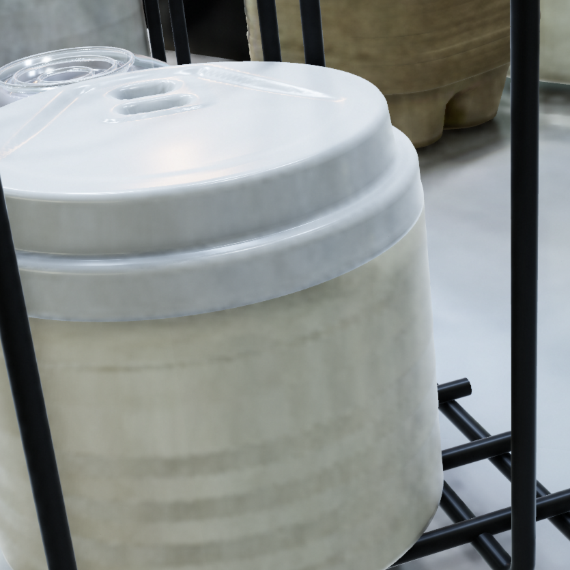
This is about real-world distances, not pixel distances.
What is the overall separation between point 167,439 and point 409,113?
1.063 ft

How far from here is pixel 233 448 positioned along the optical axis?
20.7cm

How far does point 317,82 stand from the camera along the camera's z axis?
0.797 ft

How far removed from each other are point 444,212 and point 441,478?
21.9cm

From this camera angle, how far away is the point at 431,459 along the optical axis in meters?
0.24

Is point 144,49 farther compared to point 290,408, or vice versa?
point 144,49

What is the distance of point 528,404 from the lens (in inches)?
8.22

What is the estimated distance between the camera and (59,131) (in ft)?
0.77

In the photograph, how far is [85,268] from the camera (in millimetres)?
196

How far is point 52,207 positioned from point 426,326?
0.07m

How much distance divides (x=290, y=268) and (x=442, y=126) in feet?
1.10

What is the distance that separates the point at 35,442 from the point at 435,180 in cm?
33.0

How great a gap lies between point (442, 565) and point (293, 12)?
0.29 m

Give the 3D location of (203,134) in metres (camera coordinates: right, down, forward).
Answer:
(-0.014, -0.026, 0.221)

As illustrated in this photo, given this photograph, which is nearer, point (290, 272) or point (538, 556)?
point (290, 272)

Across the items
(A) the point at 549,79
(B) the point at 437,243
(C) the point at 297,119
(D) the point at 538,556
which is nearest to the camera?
(C) the point at 297,119

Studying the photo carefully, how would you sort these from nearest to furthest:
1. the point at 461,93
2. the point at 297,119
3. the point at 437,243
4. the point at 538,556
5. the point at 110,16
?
the point at 297,119 → the point at 538,556 → the point at 110,16 → the point at 437,243 → the point at 461,93

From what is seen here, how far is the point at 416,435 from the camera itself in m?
0.23

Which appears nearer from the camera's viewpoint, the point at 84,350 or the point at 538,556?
the point at 84,350

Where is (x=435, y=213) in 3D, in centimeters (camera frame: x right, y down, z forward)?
(5.5, -2.6, 45.8)

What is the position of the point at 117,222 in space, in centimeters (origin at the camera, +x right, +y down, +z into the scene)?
(-2.6, -1.0, 19.6)

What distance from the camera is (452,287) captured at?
39.9 cm

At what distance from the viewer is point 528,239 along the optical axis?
0.20m
